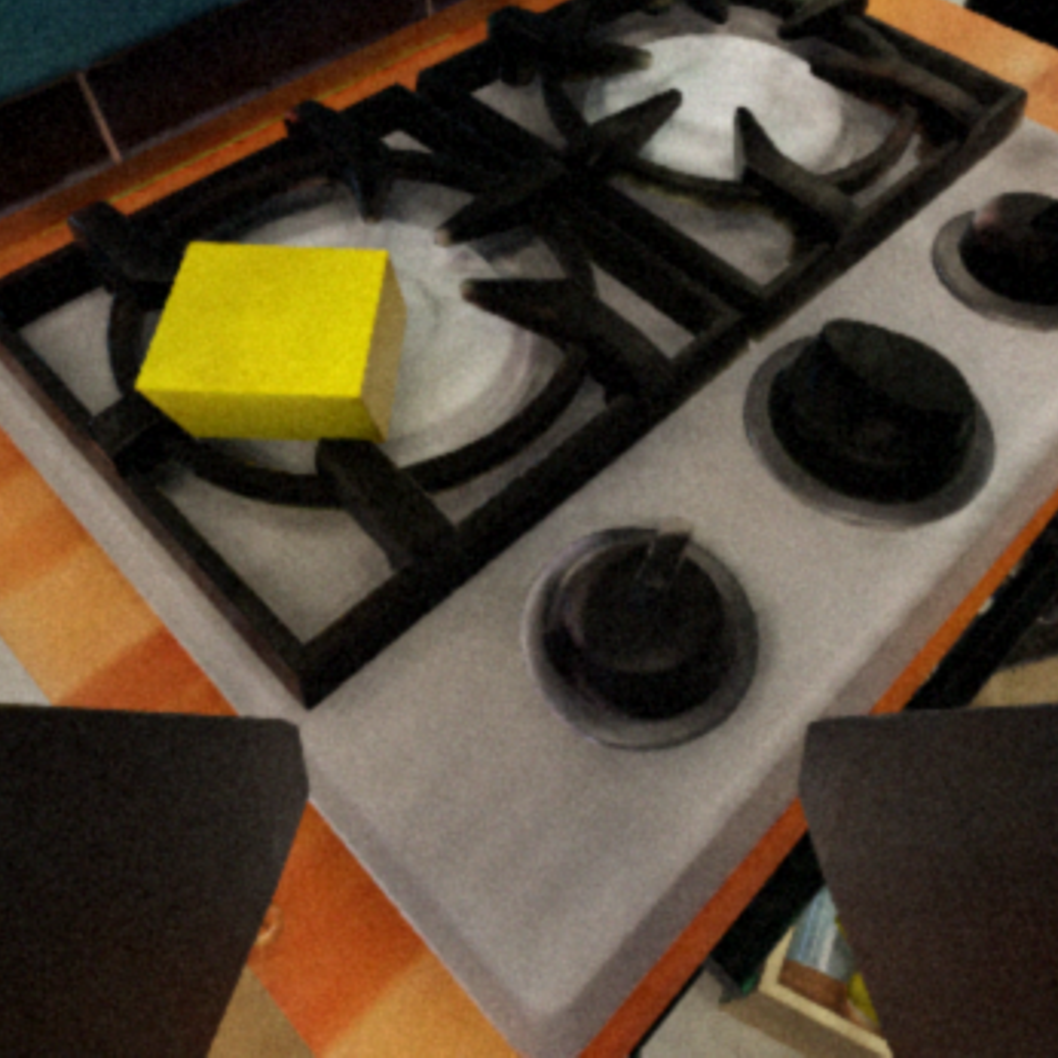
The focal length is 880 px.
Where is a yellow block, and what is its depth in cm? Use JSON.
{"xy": [310, 368], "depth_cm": 16.1}
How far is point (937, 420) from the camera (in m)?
0.19
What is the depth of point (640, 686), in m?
0.16
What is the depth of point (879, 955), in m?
0.09
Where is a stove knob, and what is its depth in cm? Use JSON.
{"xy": [643, 616], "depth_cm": 16.7}
